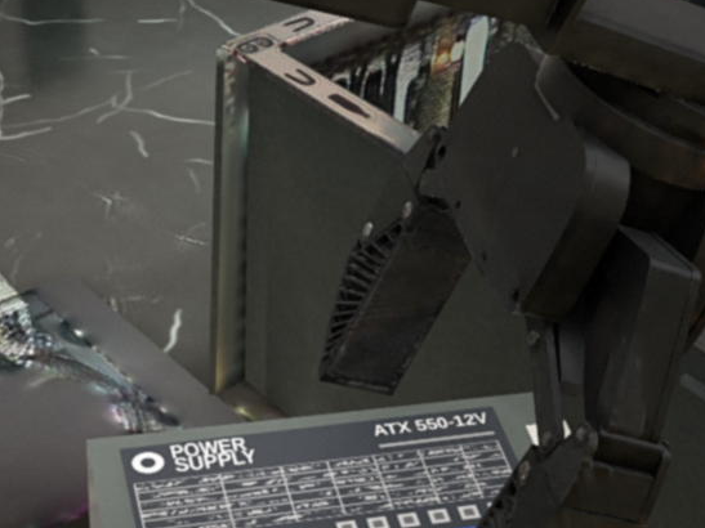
The camera is separated from pixel (x=165, y=466) by 0.541 m.
In the real scene, pixel (x=275, y=376) and pixel (x=371, y=111) are separated by 0.164 m, point to point.
Along the camera's viewing axis, pixel (x=371, y=111) is 0.656 m out.
